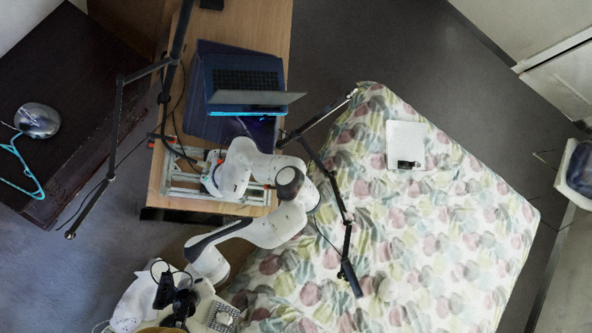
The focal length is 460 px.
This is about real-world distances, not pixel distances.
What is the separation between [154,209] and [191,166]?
0.733m

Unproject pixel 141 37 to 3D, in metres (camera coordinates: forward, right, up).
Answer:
(2.278, -0.763, 0.638)

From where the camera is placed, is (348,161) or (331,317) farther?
(348,161)

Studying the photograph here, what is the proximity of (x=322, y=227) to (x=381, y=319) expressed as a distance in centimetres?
64.4

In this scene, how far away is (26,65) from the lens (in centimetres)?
197.6

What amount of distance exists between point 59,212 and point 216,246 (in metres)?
0.903

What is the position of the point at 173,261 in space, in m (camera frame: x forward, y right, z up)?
(2.765, -0.737, -0.571)

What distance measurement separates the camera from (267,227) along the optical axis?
1502mm

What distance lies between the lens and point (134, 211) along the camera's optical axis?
9.013ft

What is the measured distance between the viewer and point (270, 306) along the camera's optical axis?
2.432 meters

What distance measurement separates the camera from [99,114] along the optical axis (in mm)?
2042

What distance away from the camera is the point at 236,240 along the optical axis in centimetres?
292.9

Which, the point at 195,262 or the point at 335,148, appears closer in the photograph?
the point at 195,262

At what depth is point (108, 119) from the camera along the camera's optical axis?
2.112m

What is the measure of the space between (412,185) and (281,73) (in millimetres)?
1299

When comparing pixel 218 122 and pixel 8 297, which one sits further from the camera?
pixel 8 297

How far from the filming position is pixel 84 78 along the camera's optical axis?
205.1 centimetres
